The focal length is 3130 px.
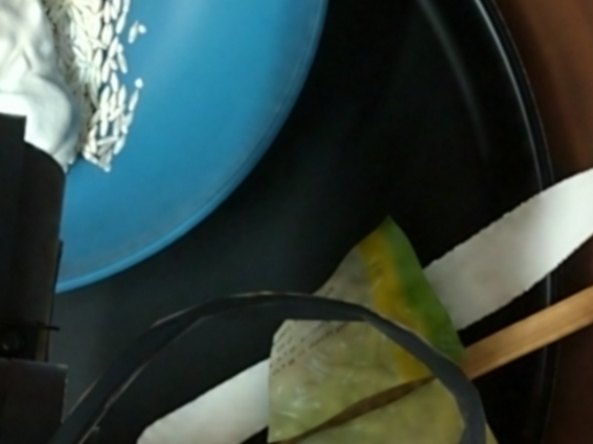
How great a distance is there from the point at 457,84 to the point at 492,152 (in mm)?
23

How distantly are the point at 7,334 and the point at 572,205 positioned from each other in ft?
1.00

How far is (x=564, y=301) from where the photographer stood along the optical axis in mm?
901

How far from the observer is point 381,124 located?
3.034ft

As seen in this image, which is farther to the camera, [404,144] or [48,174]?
[404,144]

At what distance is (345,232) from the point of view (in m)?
0.92

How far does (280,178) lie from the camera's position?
0.92 m

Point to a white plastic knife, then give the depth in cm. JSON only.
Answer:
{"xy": [579, 203], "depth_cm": 90.7}

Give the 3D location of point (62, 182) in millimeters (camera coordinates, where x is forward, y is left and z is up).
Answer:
(689, 52, 9)

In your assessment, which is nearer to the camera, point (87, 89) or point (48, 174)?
point (48, 174)

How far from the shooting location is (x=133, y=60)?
0.92 m

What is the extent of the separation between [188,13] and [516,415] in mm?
152

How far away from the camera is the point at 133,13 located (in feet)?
3.01

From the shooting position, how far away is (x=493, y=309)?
910 millimetres

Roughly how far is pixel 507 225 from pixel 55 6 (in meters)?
0.15

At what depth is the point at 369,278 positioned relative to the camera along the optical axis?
0.89 metres

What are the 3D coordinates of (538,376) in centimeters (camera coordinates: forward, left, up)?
(90.9, -7.0, -4.5)

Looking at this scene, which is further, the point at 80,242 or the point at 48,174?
the point at 80,242
